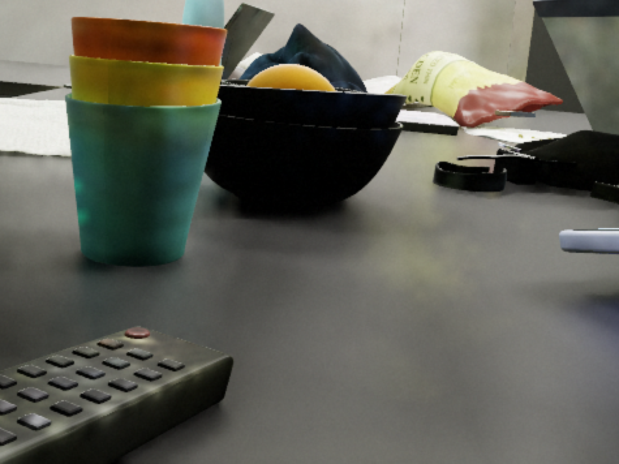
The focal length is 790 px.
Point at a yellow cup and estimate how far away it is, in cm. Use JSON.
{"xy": [146, 85], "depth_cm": 36.9}
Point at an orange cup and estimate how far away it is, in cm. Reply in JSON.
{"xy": [184, 42], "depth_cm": 37.2}
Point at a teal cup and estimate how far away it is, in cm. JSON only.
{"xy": [119, 203], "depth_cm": 38.3}
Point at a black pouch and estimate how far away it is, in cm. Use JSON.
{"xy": [601, 166], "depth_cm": 74.7}
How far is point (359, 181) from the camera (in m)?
0.56
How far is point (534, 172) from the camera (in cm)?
77.4
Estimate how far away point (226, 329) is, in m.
0.32
